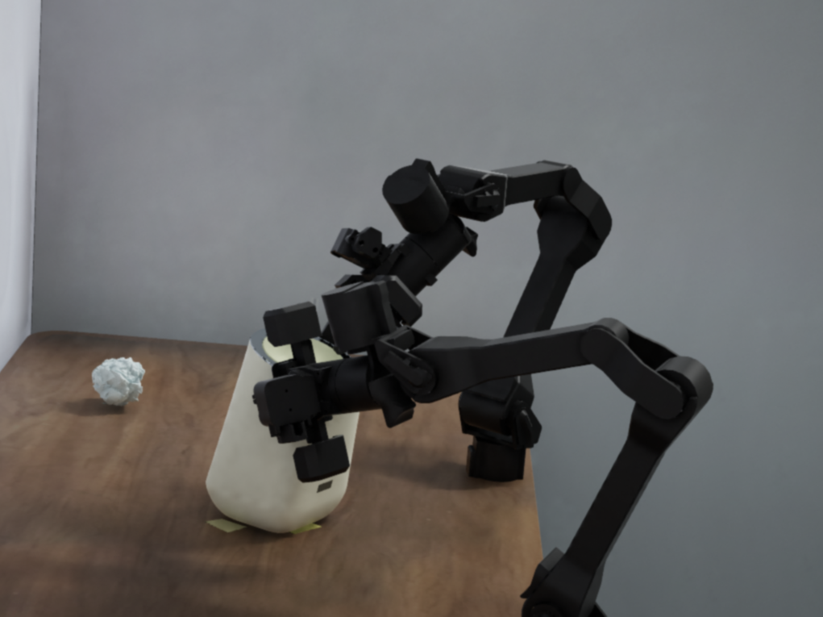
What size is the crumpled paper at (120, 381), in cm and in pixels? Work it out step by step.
Physical size ≈ 6.2 cm
Opposite edges: (92, 381), (140, 381)
Size in pixels = 140 - 92 = 48 px
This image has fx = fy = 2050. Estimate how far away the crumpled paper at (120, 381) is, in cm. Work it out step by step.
Distance = focal length × physical size / size in pixels = 2050 × 6.2 / 48 = 264.8 cm
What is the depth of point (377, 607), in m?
2.12
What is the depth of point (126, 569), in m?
2.18
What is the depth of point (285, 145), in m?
2.99
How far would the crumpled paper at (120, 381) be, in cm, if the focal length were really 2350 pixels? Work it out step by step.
Distance = focal length × physical size / size in pixels = 2350 × 6.2 / 48 = 303.5 cm
